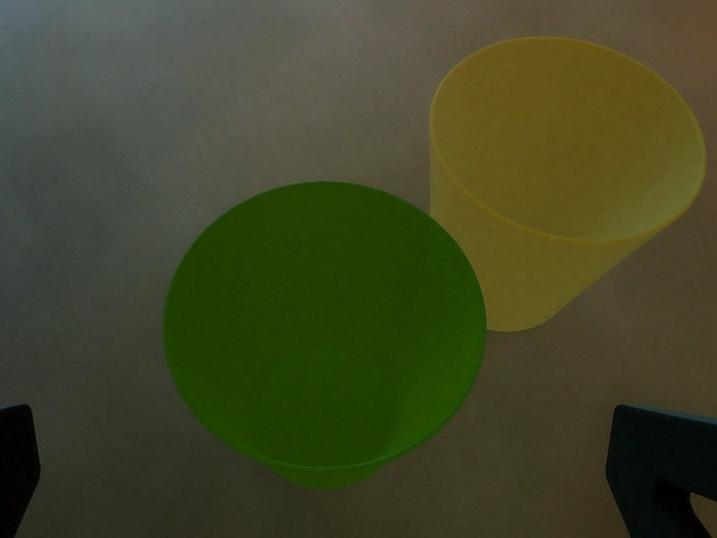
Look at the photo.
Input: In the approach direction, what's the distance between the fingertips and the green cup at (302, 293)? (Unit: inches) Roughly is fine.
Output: 4 inches.
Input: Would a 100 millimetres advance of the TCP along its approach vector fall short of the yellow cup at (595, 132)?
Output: Yep.
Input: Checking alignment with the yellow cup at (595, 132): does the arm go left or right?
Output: Right.
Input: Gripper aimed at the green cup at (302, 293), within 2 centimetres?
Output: Yep.
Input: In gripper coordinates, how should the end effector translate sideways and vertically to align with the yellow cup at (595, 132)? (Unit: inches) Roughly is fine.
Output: Right: 4 inches, up: 2 inches.
